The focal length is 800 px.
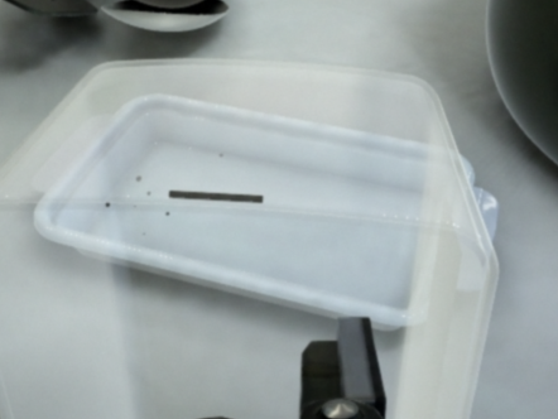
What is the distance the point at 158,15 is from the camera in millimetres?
393

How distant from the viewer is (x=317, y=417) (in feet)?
0.397

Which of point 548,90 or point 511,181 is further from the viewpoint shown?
point 511,181

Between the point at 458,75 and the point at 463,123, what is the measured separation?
0.044m

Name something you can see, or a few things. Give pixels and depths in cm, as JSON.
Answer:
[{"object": "slotted turner", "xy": [71, 5], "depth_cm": 43.3}]

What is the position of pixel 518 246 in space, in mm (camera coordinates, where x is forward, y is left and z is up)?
(322, -96, -15)

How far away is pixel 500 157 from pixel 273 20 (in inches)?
6.60

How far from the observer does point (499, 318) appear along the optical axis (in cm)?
29.4

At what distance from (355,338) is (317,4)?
36.2 cm

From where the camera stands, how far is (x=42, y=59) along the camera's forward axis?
43.2cm

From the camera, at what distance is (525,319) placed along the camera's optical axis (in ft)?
0.962

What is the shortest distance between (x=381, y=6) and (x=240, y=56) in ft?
0.330

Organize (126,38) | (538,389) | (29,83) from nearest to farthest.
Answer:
(538,389), (29,83), (126,38)

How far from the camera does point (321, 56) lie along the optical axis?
0.434m

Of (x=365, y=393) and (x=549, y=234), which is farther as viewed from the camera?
(x=549, y=234)

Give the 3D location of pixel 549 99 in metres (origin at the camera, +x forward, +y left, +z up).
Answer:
(0.322, -0.109, 0.045)

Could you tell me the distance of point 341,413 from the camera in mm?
119

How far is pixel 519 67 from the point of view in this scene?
0.336 meters
